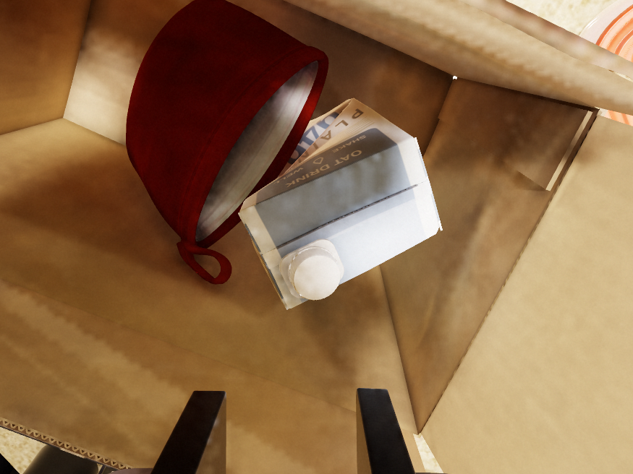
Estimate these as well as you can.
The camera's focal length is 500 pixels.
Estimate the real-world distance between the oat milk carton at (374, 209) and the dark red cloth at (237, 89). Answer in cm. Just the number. 10.5
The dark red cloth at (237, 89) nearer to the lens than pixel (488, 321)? No.
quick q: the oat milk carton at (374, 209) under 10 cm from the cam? No.
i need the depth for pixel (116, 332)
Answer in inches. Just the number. 8.8
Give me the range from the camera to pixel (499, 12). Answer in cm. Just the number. 10.6
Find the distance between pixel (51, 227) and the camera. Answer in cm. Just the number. 27.8
